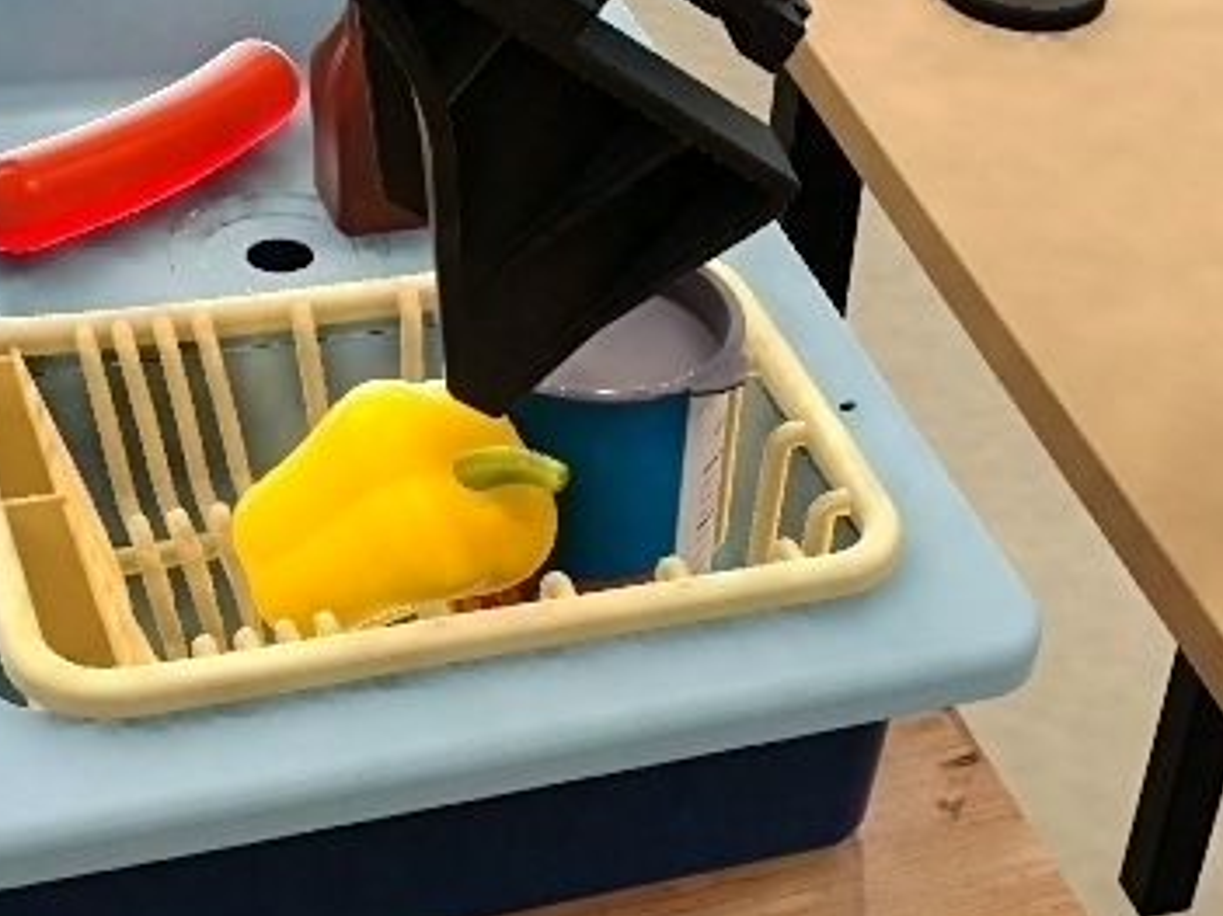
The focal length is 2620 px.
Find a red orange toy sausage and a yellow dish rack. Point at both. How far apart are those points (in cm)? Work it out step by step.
Red orange toy sausage: pixel (158, 154), depth ≈ 71.8 cm
Yellow dish rack: pixel (36, 510), depth ≈ 53.0 cm
Difference in the image plane ≈ 10.3 cm
Depth difference = 71.8 - 53.0 = 18.8 cm
Total distance = √(difference in the image plane² + depth difference²) = √(10.3² + 18.8²) = 21.4 cm
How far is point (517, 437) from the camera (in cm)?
54.1
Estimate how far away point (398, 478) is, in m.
0.514
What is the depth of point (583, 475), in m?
0.552
